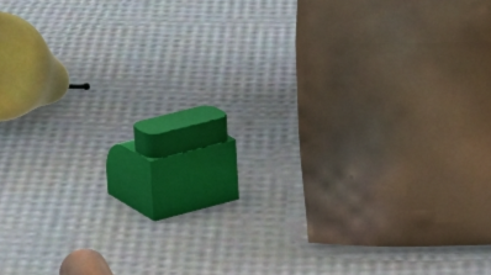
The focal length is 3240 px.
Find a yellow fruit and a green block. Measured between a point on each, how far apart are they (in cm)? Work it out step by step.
Yellow fruit: at (0, 46), depth ≈ 215.9 cm
Green block: at (172, 180), depth ≈ 201.5 cm
Offset across the image ≈ 15.2 cm
Depth offset = 215.9 - 201.5 = 14.4 cm
Distance = sqrt(offset across the image^2 + depth offset^2) = sqrt(15.2^2 + 14.4^2) = 20.9 cm
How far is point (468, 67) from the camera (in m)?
1.906
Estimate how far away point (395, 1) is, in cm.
189.6
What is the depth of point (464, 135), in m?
1.922
